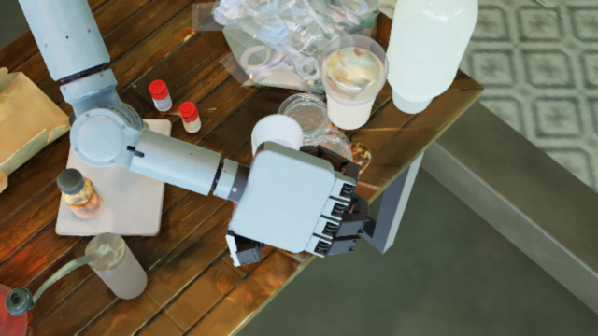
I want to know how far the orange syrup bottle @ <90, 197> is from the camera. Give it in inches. around 35.6 in
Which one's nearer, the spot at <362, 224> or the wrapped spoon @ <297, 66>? the spot at <362, 224>
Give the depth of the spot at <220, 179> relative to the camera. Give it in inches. around 28.4 in
